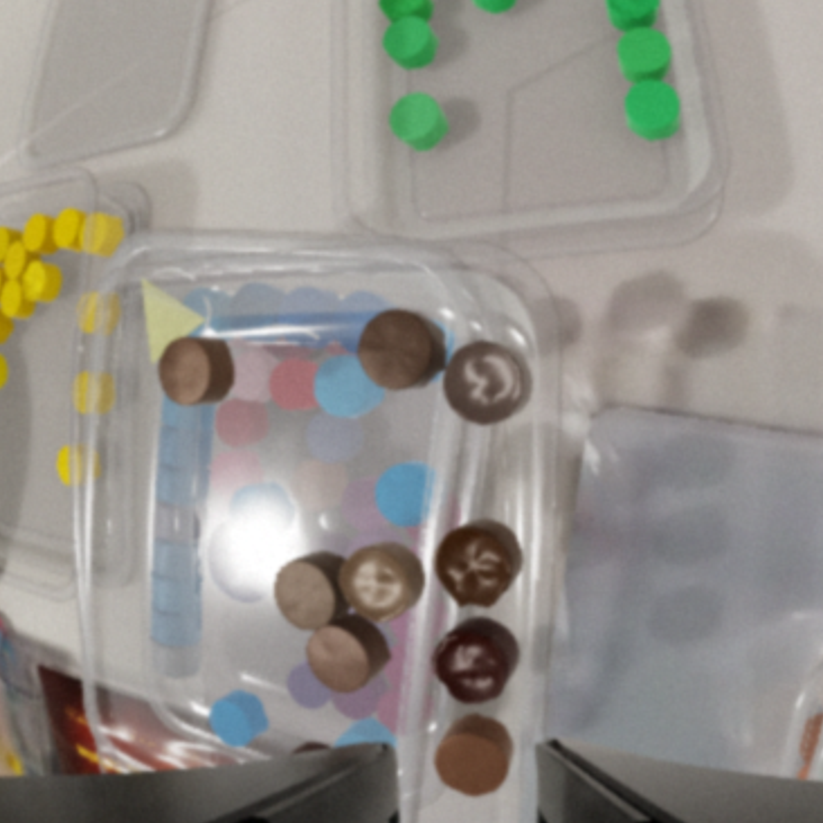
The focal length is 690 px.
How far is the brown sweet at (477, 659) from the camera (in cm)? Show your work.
Physical size ≈ 1.7 cm
Edge pixels: (449, 631), (503, 685)
Apparent size = sqrt((503 - 449)^2 + (685 - 631)^2) = 76 px
Distance = focal length * physical size / apparent size = 690 * 1.7 / 76 = 15.4 cm
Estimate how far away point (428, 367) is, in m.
0.146
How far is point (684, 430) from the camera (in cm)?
20.6
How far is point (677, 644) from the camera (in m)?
0.207
